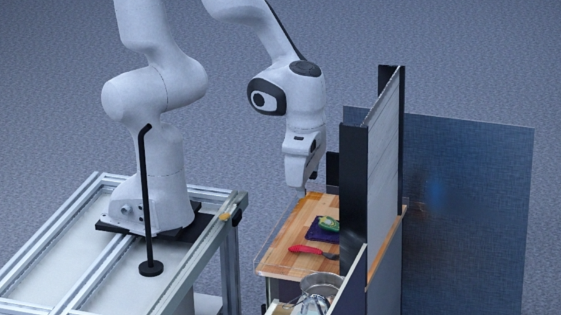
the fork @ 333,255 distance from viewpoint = 2.94 m.
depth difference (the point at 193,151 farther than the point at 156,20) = 1.71 m.
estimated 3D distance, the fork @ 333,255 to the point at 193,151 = 1.70 m.
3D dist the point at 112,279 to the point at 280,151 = 1.67 m.
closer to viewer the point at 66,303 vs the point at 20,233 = The point at 66,303.
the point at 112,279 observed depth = 2.95 m.
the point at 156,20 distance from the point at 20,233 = 1.44 m.
